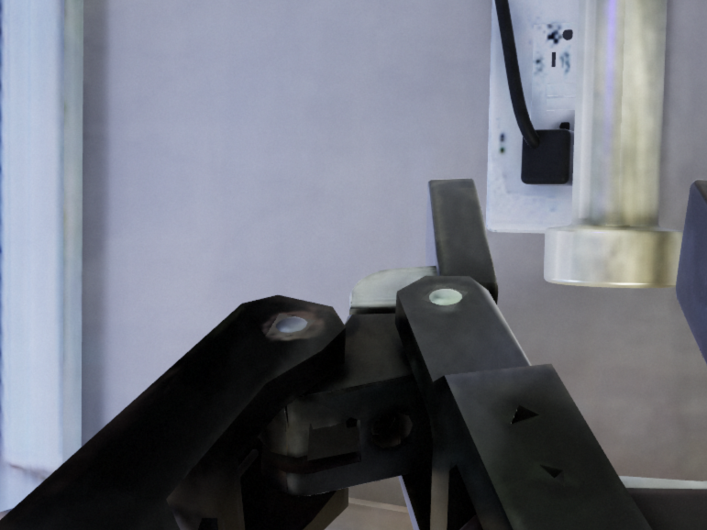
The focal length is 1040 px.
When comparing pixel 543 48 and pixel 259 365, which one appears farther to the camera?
pixel 543 48

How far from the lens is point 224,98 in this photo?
565 mm

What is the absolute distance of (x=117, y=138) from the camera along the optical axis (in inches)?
23.74

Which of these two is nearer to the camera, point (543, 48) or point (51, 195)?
point (543, 48)

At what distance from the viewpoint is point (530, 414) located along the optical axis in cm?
9.6

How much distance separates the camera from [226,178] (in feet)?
1.858

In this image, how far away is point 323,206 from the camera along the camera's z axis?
53.7 cm

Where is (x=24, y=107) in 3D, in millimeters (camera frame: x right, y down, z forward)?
(-195, -93, 617)

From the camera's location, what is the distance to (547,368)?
103 millimetres

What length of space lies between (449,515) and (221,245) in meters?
0.473

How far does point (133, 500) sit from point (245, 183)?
473mm

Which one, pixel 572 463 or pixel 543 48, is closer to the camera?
pixel 572 463

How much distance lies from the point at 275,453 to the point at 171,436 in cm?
2.6

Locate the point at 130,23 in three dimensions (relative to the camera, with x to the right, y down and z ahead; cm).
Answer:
(-12.8, -13.8, 59.6)

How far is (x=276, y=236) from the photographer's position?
1.809 ft

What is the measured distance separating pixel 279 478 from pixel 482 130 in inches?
15.19

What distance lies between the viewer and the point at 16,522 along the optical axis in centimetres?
9.2

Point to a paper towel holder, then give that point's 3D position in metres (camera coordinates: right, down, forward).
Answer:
(620, 210), at (0.066, -0.014, 0.256)
